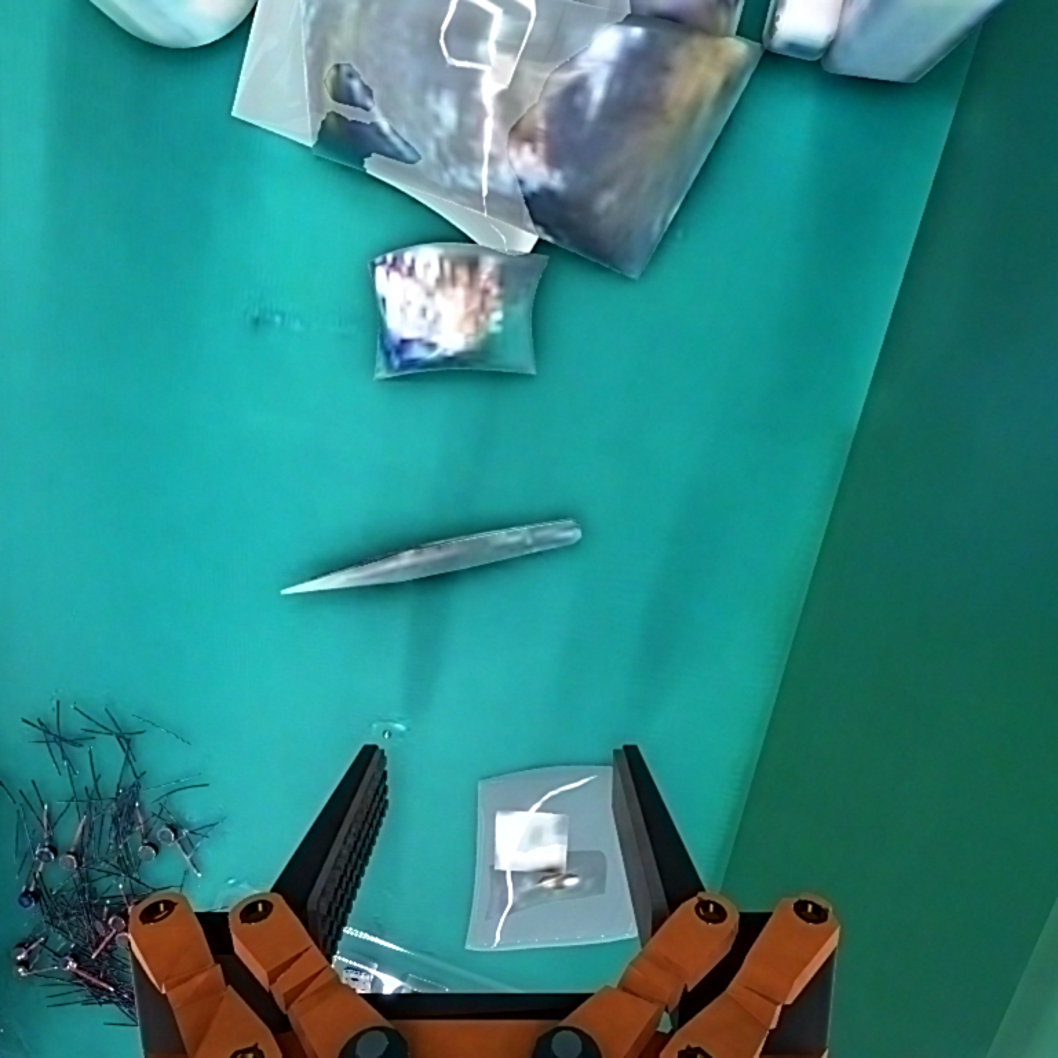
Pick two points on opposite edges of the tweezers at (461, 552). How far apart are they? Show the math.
Physical span ≈ 9.7 cm
Endpoints: (283, 588), (579, 529)
Apparent span = √((579 − 283)² + (588 − 529)²) = 302 px
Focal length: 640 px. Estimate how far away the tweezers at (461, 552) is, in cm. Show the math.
Depth = focal length × physical span / apparent span = 640 × 9.7 / 302 = 20.6 cm
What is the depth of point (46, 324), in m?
0.203
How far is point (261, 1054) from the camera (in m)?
0.095
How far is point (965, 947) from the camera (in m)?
0.241
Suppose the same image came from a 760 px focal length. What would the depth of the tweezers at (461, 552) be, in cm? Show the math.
Depth = focal length × physical span / apparent span = 760 × 9.7 / 302 = 24.4 cm
